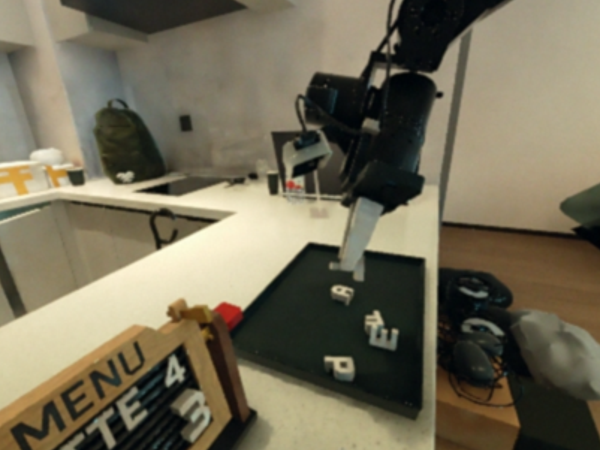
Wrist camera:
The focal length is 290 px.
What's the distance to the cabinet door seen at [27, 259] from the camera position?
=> 126 centimeters
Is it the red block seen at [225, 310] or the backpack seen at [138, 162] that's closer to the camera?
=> the red block
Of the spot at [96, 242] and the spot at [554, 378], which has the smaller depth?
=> the spot at [554, 378]
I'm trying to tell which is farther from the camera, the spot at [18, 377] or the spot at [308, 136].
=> the spot at [18, 377]
